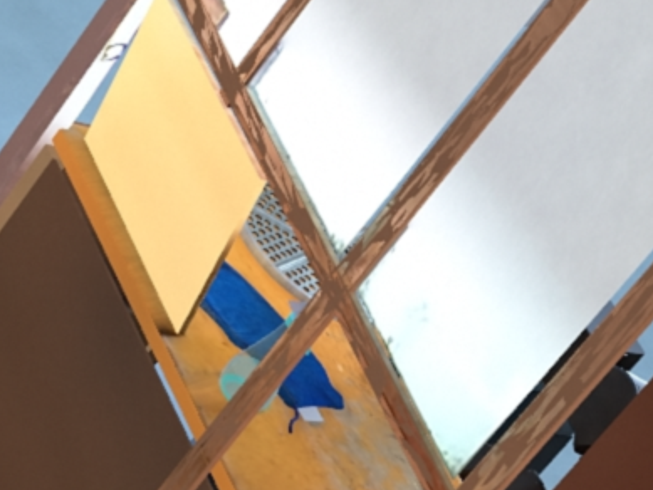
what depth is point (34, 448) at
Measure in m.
about 4.44 m
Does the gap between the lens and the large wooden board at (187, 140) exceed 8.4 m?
no
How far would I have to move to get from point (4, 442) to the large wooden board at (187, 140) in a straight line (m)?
about 0.55 m
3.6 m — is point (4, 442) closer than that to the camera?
no
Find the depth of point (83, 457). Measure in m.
about 4.35 m
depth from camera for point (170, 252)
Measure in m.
about 4.33 m
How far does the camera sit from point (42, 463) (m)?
about 4.42 m
